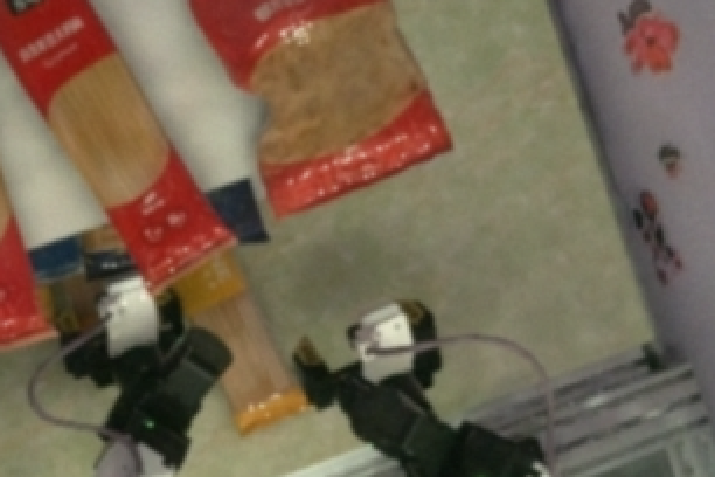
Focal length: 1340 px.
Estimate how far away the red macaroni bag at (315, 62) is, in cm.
113.9
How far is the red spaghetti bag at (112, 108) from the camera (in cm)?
113.5
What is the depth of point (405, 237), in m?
1.551
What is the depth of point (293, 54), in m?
1.129
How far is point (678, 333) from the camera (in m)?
1.621
